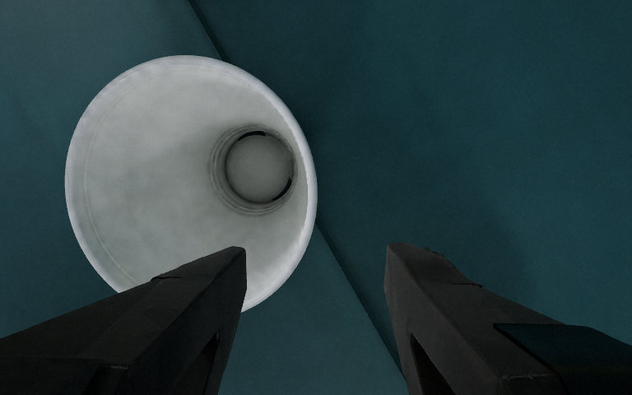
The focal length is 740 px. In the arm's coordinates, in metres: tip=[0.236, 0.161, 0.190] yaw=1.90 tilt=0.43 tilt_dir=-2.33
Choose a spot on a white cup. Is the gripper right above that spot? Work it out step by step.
White cup: pixel (186, 178)
Spot straight below the gripper: (383, 191)
Offset right in the picture ~ -0.073 m
Offset up in the picture ~ 0.004 m
Picture right, in the arm's axes = (cos(yaw), sin(yaw)) = (cos(1.90), sin(1.90)) = (-0.323, 0.946)
Picture up, in the arm's axes = (-sin(yaw), cos(yaw)) = (-0.946, -0.323)
Move = offset right * picture right + offset up * picture up = -0.073 * (-0.323, 0.946) + 0.004 * (-0.946, -0.323) = (0.020, -0.070) m
Goal = tip + move = (0.236, 0.161) + (0.020, -0.070) = (0.256, 0.091) m
Distance to move = sqrt(0.020**2 + (-0.070)**2) = 0.073 m
Lined up (within 0.02 m)? 0.073 >= 0.02, so no
